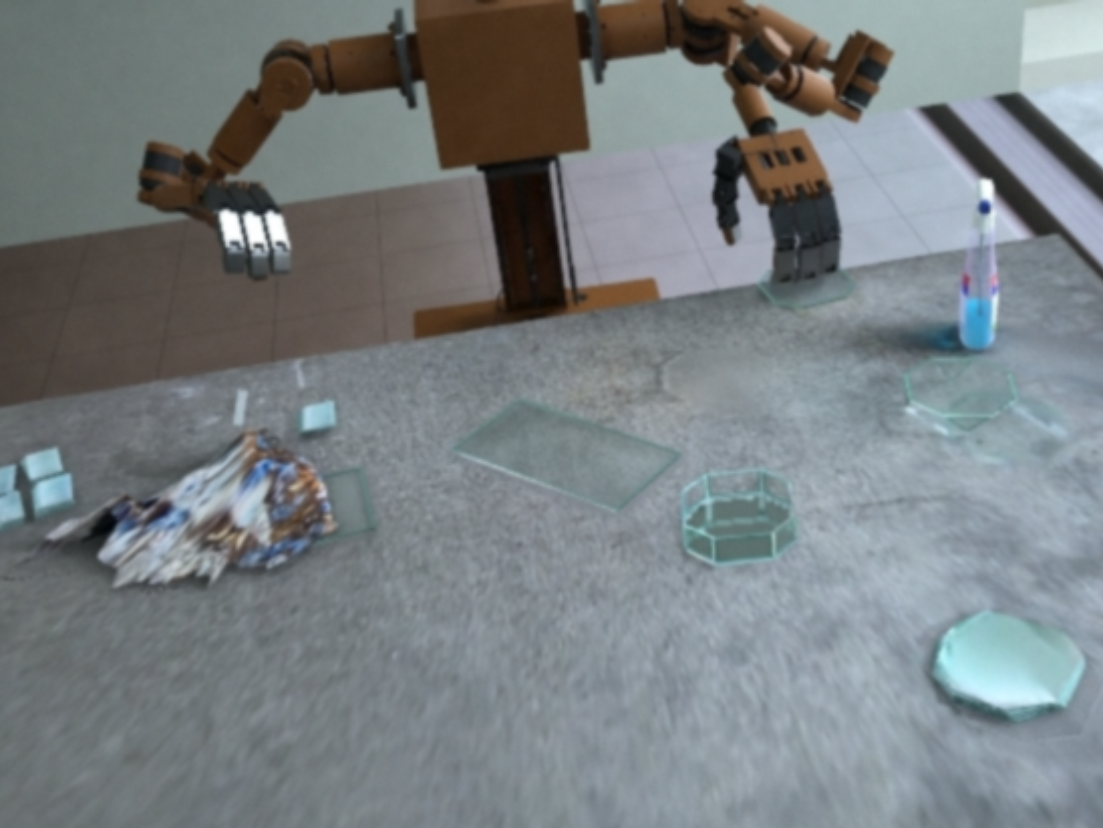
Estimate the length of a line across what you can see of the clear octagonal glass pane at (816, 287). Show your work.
Real span ≈ 15.1 cm
Edges: (760, 289), (853, 287)
Span in the image = √((853 − 760)² + (289 − 287)²) = 93 px
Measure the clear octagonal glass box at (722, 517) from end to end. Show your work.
Real span ≈ 14.5 cm
Edges: (682, 522), (792, 511)
Span in the image = √((792 − 682)² + (522 − 511)²) = 111 px
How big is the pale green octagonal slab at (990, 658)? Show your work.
Real span ≈ 14.1 cm
Edges: (944, 645), (1068, 681)
Span in the image = √((1068 − 944)² + (681 − 645)²) = 129 px
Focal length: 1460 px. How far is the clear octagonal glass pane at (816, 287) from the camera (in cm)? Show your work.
Depth = focal length × real span / span in the image = 1460 × 15.1 / 93 = 237.1 cm
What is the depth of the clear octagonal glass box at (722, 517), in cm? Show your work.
Depth = focal length × real span / span in the image = 1460 × 14.5 / 111 = 190.7 cm
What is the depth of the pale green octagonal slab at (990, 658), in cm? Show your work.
Depth = focal length × real span / span in the image = 1460 × 14.1 / 129 = 159.6 cm
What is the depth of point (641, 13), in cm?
276.2
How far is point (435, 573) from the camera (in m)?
1.888
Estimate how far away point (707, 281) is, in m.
4.103
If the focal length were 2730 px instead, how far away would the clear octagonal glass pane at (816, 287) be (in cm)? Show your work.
Depth = focal length × real span / span in the image = 2730 × 15.1 / 93 = 443.3 cm
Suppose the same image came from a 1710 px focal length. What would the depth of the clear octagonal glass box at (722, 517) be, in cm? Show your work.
Depth = focal length × real span / span in the image = 1710 × 14.5 / 111 = 223.4 cm
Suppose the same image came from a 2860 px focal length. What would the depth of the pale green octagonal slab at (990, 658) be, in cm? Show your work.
Depth = focal length × real span / span in the image = 2860 × 14.1 / 129 = 312.6 cm
